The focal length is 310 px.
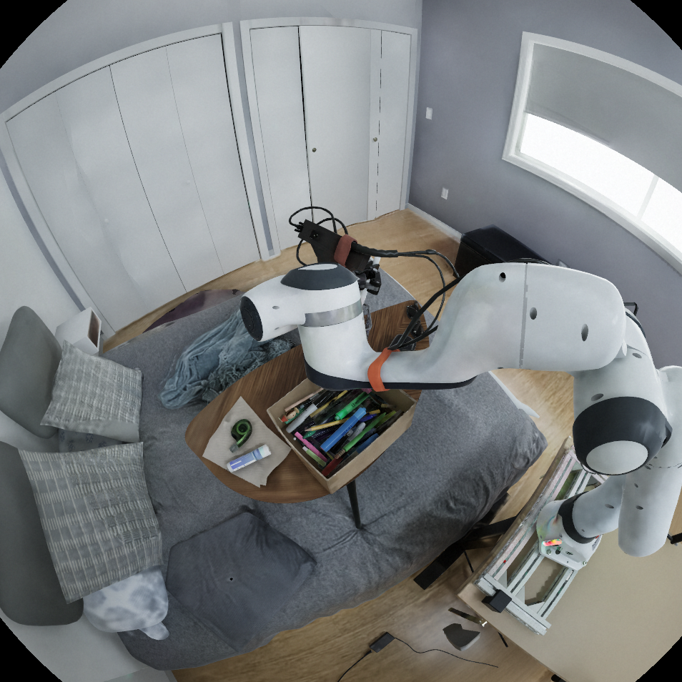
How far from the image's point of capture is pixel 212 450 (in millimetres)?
642

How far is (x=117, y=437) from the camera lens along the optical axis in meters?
0.978

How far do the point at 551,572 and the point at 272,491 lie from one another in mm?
774

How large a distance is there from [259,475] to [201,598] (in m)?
0.663

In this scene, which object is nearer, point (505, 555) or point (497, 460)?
point (505, 555)

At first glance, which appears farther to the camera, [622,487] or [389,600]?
[389,600]

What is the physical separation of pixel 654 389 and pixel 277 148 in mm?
2497

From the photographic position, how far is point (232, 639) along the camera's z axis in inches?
24.10

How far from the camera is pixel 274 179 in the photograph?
7.108ft

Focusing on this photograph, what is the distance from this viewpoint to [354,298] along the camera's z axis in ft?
1.308

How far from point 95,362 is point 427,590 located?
1860 mm

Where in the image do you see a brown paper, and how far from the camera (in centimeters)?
(257, 475), 60.0 centimeters

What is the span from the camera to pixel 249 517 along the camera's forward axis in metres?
0.897

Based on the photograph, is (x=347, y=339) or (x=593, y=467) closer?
(x=593, y=467)

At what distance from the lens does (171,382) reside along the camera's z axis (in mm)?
1229

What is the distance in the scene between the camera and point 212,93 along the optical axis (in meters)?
1.430

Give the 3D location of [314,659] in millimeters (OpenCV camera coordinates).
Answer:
(-136, 1444, 842)

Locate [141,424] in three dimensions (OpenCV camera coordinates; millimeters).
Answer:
(-901, 376, 1144)
